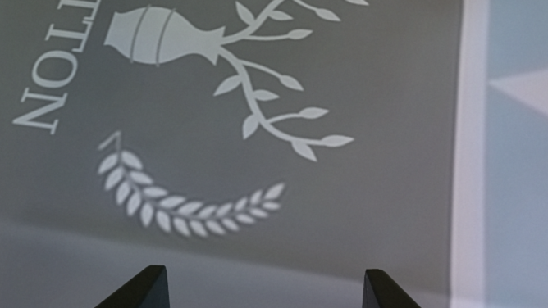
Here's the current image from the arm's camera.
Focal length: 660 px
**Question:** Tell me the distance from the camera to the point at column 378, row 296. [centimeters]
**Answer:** 9.7 centimeters

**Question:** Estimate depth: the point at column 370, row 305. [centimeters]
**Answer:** 10.3 centimeters

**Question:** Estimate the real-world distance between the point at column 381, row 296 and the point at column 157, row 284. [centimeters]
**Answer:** 3.5 centimeters

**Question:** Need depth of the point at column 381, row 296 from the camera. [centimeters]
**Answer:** 9.6 centimeters

